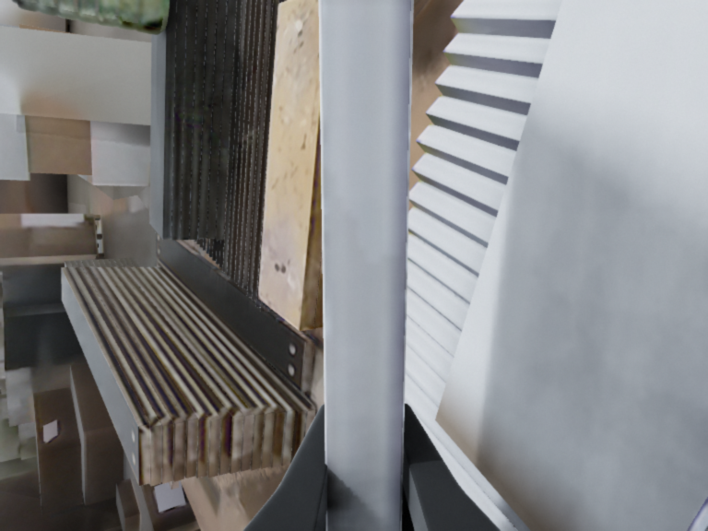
Operator: Along the viewing direction, how far away is the white board located at <362, 235>?
Robot: 8.2 centimeters
Operator: Along the viewing direction, how far away is pixel <501, 192>?
Robot: 25.0 centimeters
Operator: Along the viewing direction, how far away is the black strips located at <192, 234>?
Robot: 69.1 centimeters
Operator: Along the viewing direction, how far away is the piled strips located at <169, 403>?
Robot: 62.1 centimeters
Operator: Along the viewing direction, how far away is the piled strip located at <124, 414>?
Robot: 62.3 centimeters
Operator: Along the viewing direction, how far away is pixel <405, 515>?
Robot: 10.5 centimeters
Operator: The piled strip located at <124, 414> is how far from pixel <517, 464>?
Robot: 54.7 centimeters
